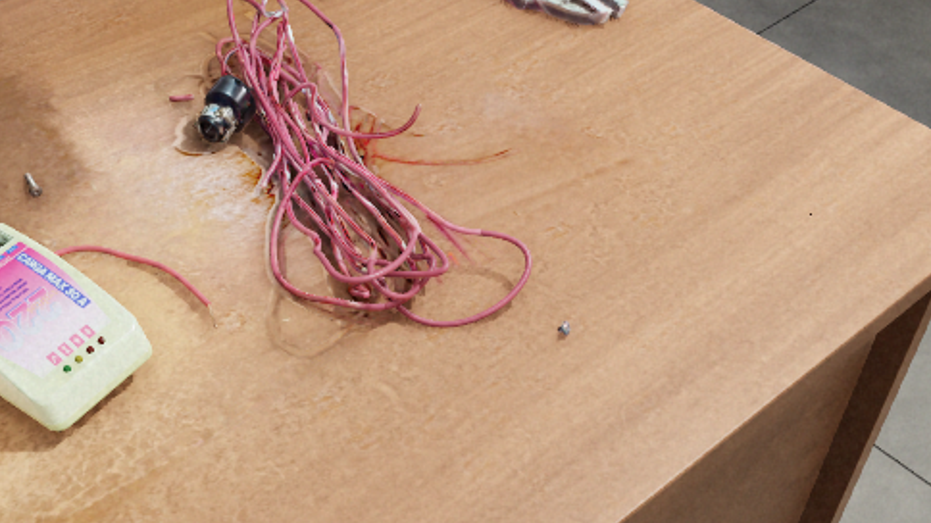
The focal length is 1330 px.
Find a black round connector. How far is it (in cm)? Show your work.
Position in the image: (235, 108)
Opposite edges: (200, 134), (248, 86)
Size in the image = √((248 - 200)² + (134 - 86)²) = 68 px
True size ≈ 4.3 cm
Depth = focal length × true size / size in the image = 1330 × 4.3 / 68 = 84.1 cm
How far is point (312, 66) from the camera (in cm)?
90.8
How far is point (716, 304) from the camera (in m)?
0.75
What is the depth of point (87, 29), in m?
0.94
